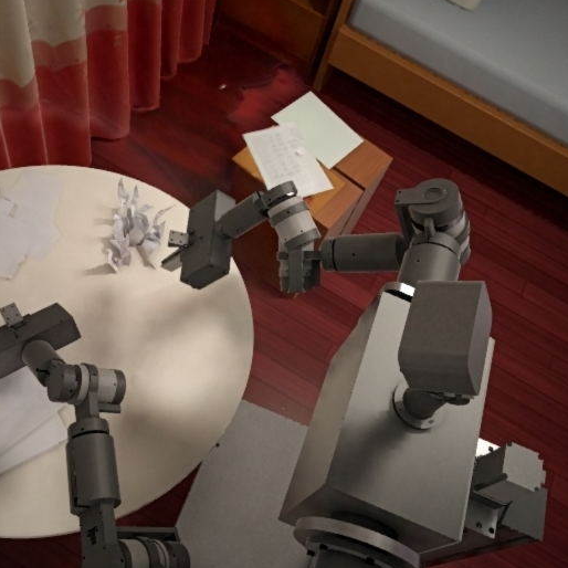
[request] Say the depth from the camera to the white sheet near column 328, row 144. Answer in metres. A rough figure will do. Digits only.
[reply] 2.0
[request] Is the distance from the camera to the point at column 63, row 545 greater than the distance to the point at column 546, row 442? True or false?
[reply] False
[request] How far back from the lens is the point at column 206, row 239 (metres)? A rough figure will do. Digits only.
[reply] 1.0
